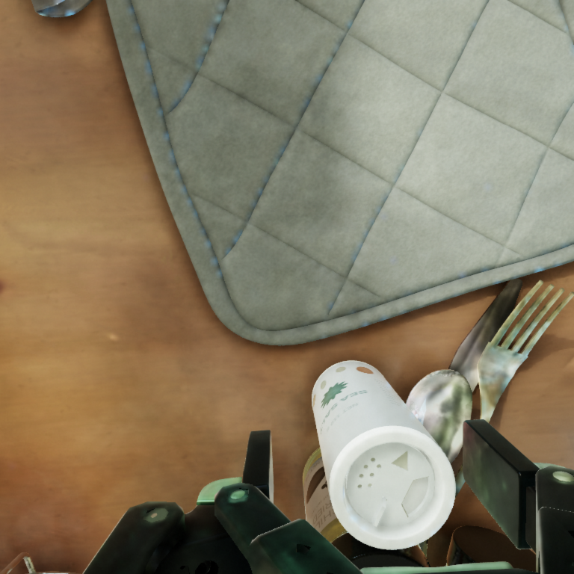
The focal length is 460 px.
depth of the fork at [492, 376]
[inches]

9.2 in.

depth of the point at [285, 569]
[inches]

3.2 in.

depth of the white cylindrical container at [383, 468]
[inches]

5.9 in.

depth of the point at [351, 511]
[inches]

5.9 in.

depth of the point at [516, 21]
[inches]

8.6 in.

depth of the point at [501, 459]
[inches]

5.2 in.

